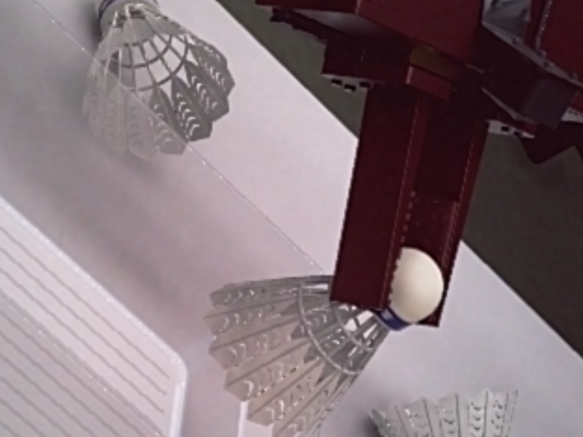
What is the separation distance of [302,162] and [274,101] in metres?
0.031

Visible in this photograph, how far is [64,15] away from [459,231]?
272mm

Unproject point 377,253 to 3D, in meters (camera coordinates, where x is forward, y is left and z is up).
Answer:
(1.131, -0.029, -0.012)

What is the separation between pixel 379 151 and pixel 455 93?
4.4 centimetres

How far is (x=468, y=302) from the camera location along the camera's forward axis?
153.7cm

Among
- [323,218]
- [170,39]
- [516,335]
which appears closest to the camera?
[170,39]

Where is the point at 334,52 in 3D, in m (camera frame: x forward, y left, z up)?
(1.132, -0.015, 0.057)

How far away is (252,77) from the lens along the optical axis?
4.828ft

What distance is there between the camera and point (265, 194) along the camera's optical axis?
143.0cm

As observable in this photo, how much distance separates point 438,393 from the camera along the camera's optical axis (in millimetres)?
1471

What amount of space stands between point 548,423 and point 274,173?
0.647 ft

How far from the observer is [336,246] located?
1.459 meters

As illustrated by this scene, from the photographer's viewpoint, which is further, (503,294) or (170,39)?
(503,294)

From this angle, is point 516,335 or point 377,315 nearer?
point 377,315

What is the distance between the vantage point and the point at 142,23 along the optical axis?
1.334 meters

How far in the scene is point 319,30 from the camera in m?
1.114

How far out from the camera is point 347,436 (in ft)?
4.551
